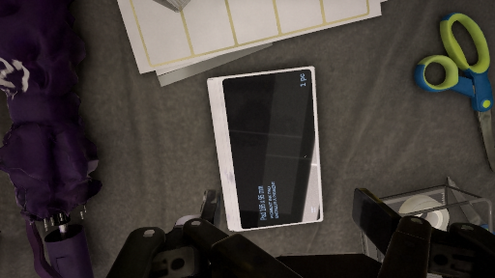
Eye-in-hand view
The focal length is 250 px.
**Question:** Moving forward 0.3 meters along where it's aimed, does the hand stay short of the spot at pixel x=84, y=9?
**Answer:** No.

**Question:** How far left or right should I steer the arm to line up with the purple umbrella at x=41, y=147 (metres)? Digits only. Count right as positive.
**Answer:** -0.227

**Question:** To get the tool pointing straight at the spot at pixel x=409, y=75, which way do I go and by how much (metres)? Digits only. Use signs: + is right and up.
**Answer:** 0.174, 0.087

**Question:** How much do the fingers need to go left or right to get in line with the spot at pixel x=305, y=157 (metres)? Digits only. Use signs: + is right.
**Answer:** 0.049

